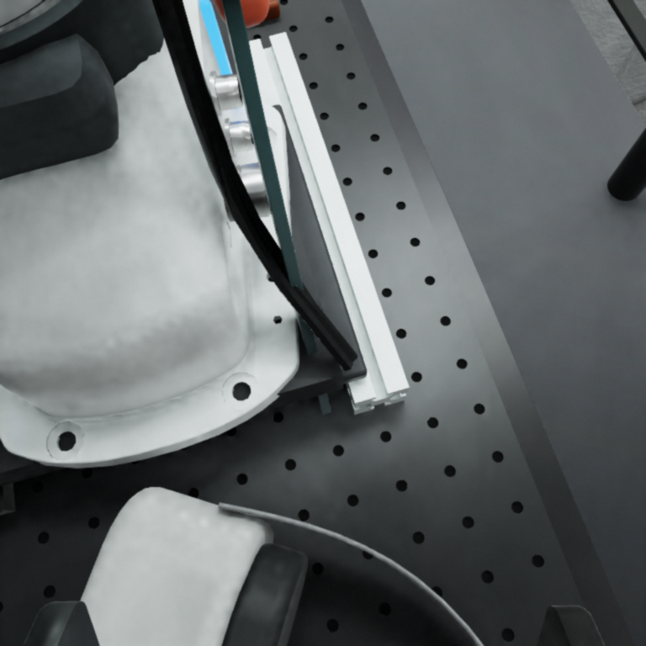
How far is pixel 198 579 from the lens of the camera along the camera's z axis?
0.214 metres

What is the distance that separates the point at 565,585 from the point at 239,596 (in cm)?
15.9

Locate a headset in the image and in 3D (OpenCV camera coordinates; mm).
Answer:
(215, 556), at (-39, 85, 218)

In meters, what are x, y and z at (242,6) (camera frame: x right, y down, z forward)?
(-0.023, -0.092, 0.173)

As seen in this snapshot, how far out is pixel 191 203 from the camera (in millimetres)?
220

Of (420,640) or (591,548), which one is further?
(591,548)

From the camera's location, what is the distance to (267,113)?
314 mm

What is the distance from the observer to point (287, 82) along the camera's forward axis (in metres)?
0.353

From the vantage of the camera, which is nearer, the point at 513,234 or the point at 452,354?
the point at 452,354

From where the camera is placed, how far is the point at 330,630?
10.94 inches

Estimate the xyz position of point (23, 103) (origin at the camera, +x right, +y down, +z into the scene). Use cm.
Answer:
(-8.6, -6.3, 17.1)

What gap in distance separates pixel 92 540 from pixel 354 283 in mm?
183

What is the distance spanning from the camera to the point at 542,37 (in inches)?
16.09

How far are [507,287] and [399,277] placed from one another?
2.54 inches

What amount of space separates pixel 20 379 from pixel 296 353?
0.112 metres

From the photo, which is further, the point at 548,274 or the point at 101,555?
the point at 548,274

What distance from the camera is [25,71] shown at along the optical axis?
0.171 m

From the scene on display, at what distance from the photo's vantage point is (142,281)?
0.215 meters
